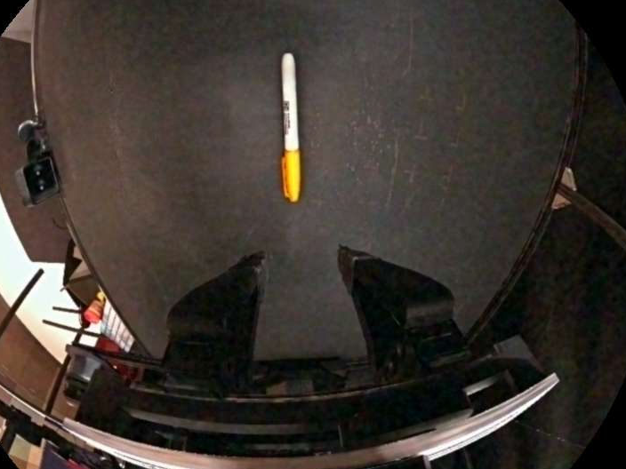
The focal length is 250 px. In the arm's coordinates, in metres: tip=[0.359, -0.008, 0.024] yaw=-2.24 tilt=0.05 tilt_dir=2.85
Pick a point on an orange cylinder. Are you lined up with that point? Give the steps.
Orange cylinder: at (290, 176)
Where the gripper would land: (292, 188)
Gap right in the image ≈ -0.001 m
Gap up in the image ≈ 0.012 m
Image right, in the arm's axes = (cos(yaw), sin(yaw)) = (cos(-2.24), sin(-2.24)) = (-0.620, -0.784)
Image up, in the arm's axes = (-sin(yaw), cos(yaw)) = (0.784, -0.620)
Move = gap right × image right + gap up × image up = -0.001 × (-0.620, -0.784) + 0.012 × (0.784, -0.620) = (0.010, -0.007) m
New position = tip + move = (0.359, -0.008) + (0.010, -0.007) = (0.369, -0.015) m
Distance to move = √(0.010² + (-0.007)²) = 0.012 m
Lined up (within 0.02 m)? 0.012 < 0.02, so yes
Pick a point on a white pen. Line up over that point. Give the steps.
White pen: at (287, 104)
Where the gripper would land: (292, 188)
Gap right in the image ≈ -0.002 m
Gap up in the image ≈ 0.078 m
Image right, in the arm's axes = (cos(yaw), sin(yaw)) = (cos(-2.24), sin(-2.24)) = (-0.620, -0.784)
Image up, in the arm's axes = (-sin(yaw), cos(yaw)) = (0.784, -0.620)
Move = gap right × image right + gap up × image up = -0.002 × (-0.620, -0.784) + 0.078 × (0.784, -0.620) = (0.062, -0.047) m
New position = tip + move = (0.359, -0.008) + (0.062, -0.047) = (0.421, -0.055) m
Distance to move = √(0.062² + (-0.047)²) = 0.078 m
Lined up to begin with (within 0.02 m)? 0.078 ≥ 0.02, so no
